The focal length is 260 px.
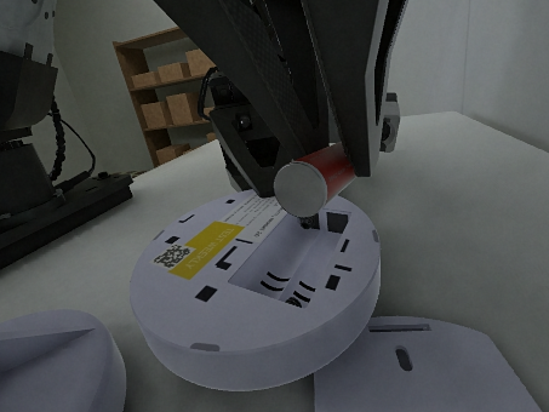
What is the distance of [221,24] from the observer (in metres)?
0.051

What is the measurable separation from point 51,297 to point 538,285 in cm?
25.4

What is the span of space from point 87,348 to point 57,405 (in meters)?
0.018

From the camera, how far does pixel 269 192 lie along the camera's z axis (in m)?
0.137

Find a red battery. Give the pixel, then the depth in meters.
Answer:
[295, 193], 0.062 meters

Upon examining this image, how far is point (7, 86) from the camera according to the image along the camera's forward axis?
0.591ft

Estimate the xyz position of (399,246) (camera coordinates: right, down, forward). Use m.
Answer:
(0.072, 0.021, 0.151)

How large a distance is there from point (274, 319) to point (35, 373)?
0.244 ft

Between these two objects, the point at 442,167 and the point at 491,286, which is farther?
the point at 442,167

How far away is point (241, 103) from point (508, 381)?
18.2cm

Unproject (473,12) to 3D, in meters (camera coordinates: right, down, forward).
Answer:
(0.353, -0.344, 0.405)

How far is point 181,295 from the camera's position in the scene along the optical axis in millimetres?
88

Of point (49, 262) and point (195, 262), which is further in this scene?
point (49, 262)

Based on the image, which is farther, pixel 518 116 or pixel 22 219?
pixel 518 116

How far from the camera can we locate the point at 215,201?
14.5 centimetres

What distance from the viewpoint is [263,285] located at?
0.104 metres

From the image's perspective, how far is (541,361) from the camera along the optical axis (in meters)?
0.089

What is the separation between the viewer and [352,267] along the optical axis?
0.284 ft
